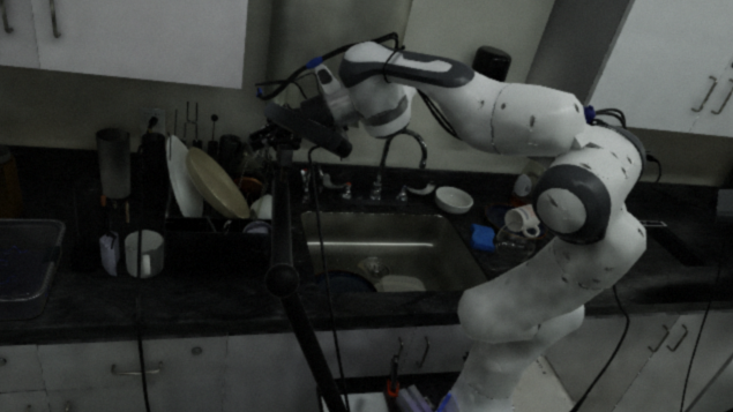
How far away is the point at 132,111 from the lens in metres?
1.452

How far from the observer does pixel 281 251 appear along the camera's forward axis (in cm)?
67.0

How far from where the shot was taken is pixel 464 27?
1.562 m

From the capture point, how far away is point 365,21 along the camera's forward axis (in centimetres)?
127.5

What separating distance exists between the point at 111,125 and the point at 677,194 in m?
2.238

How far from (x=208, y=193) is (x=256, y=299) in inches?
11.30

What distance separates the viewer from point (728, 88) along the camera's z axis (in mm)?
1533

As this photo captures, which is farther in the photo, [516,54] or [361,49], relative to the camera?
[516,54]

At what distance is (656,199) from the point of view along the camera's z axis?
2.207 metres

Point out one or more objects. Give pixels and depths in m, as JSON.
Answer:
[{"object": "cream plate", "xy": [212, 188], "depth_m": 1.289}]

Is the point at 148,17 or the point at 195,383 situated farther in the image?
the point at 195,383

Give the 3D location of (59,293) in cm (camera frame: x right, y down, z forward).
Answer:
(-69.1, 19.7, 114.1)

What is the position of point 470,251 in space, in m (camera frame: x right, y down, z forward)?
(0.333, 0.144, 1.625)

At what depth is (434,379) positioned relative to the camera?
1.308 meters

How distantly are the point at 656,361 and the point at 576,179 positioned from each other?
1455 millimetres

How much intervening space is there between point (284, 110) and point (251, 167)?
2.093ft

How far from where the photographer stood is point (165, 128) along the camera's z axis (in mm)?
1504

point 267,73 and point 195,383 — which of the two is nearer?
point 195,383
